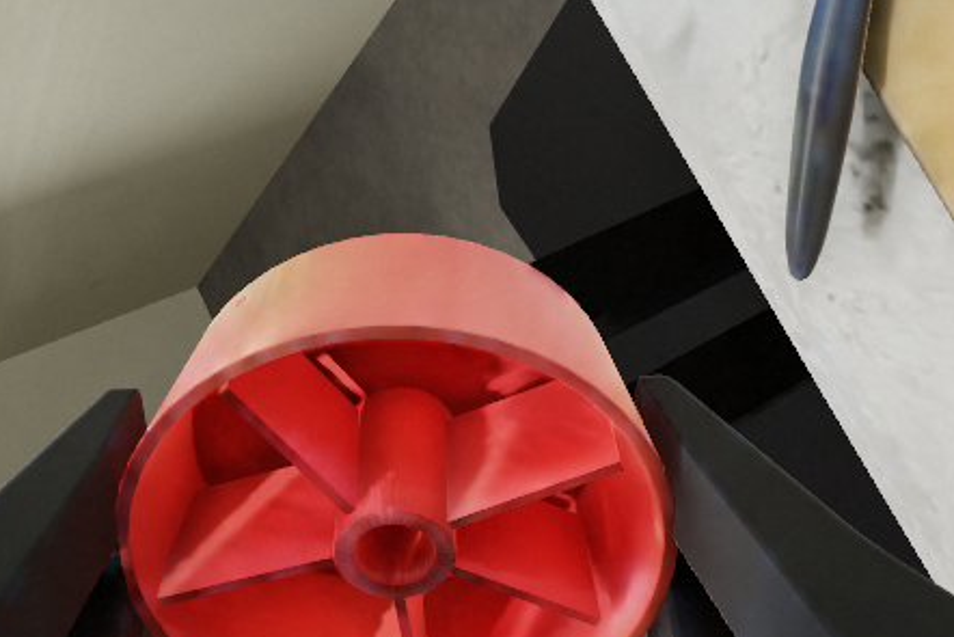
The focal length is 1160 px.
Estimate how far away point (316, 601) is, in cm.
11.7
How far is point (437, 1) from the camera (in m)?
1.577
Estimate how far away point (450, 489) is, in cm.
10.0
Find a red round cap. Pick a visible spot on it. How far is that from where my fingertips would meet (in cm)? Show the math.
Where the fingertips would meet: at (390, 432), depth ~ 11.1 cm
Red round cap: at (305, 456), depth ~ 9.4 cm
Ahead = object depth - fingertip depth = 9.4 - 11.1 = -1.7 cm
Right of the fingertips ~ -0.7 cm
Down from the fingertips ~ -0.2 cm
Straight-line distance = sqrt(ahead**2 + right**2 + down**2) = sqrt((-1.7)**2 + (-0.7)**2 + (-0.2)**2) = 1.8 cm
